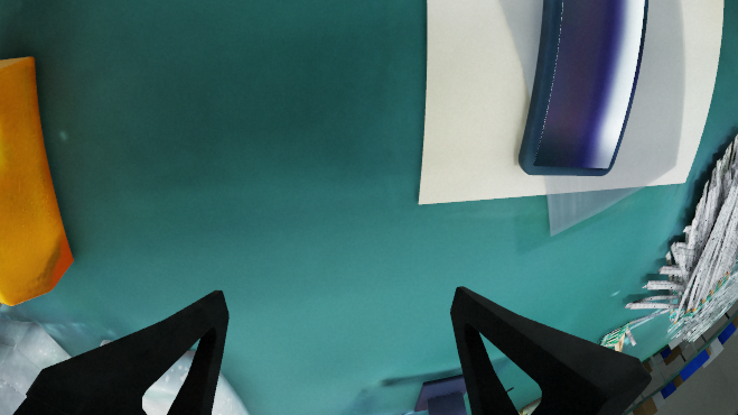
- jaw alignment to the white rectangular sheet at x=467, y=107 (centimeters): 6.3 right, 6.8 up
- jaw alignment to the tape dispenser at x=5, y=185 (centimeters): 18.3 left, 4.9 up
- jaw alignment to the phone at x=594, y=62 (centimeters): 13.2 right, 10.3 up
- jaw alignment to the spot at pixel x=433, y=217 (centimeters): 5.7 right, 0.2 up
